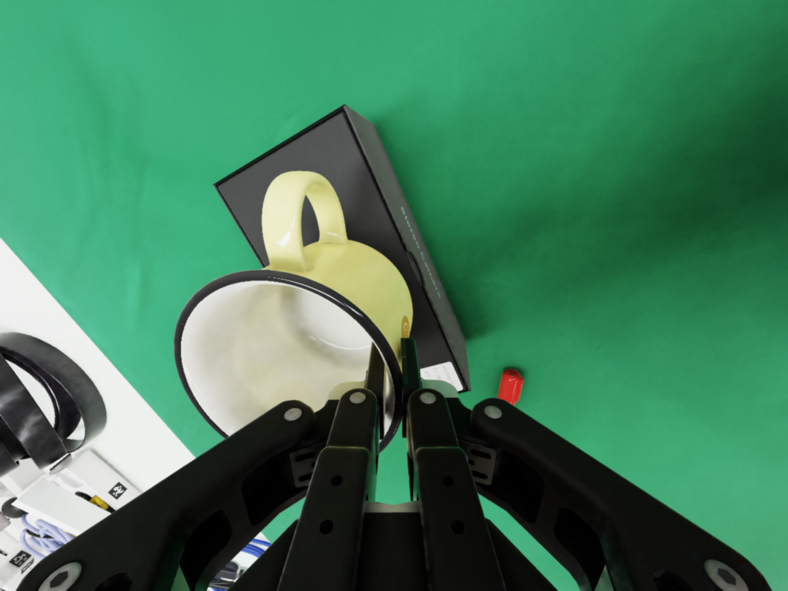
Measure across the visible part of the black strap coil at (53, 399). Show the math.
True span ≈ 18.0 cm
Opposite edges: (53, 345), (53, 473)
Span in the image = 473 − 345 = 128 px
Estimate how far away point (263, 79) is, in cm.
23.3
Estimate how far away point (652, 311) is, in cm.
25.2
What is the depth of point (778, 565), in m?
0.332
